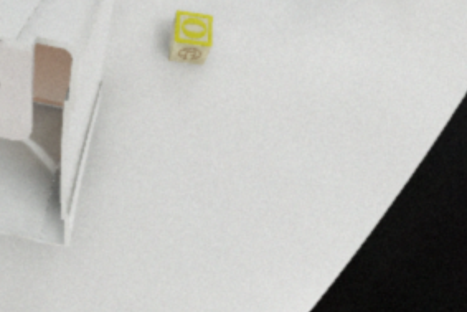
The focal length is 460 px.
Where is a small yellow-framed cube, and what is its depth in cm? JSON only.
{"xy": [197, 50], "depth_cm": 34.6}
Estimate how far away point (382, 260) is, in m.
1.221
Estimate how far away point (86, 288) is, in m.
0.259
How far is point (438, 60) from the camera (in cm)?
48.7
